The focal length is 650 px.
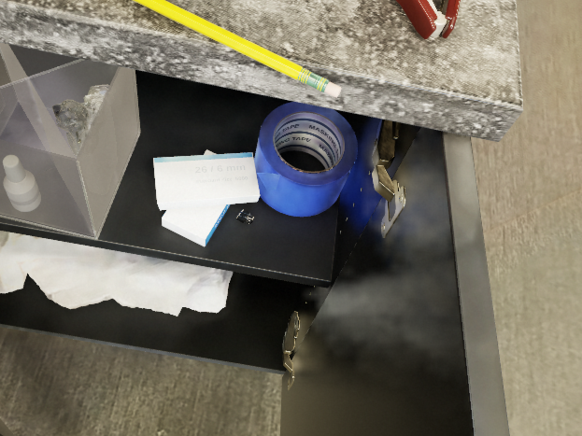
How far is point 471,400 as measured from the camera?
1.075 feet

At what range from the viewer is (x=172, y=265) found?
1021 mm

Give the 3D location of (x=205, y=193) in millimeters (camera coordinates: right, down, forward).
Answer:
(-92, -26, 701)

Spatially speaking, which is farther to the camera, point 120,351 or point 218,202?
point 120,351

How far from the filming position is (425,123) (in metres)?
0.397

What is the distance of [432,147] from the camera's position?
420 mm

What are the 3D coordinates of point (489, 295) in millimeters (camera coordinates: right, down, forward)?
(109, 43, 357)

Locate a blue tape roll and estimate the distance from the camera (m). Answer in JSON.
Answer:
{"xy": [279, 184], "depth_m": 0.702}

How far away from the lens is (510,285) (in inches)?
51.14

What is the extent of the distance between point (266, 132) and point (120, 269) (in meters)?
0.413

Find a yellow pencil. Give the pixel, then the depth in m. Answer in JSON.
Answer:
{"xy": [282, 63], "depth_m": 0.352}

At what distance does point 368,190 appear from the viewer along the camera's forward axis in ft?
2.003

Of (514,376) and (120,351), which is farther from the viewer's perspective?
(514,376)

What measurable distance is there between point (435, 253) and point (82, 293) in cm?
70.8

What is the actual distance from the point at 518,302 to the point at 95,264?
80.8 centimetres

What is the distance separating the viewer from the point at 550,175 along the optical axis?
4.754 ft

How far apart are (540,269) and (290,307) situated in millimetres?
571

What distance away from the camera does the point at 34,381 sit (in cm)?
107.2

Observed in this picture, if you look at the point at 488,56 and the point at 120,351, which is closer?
the point at 488,56
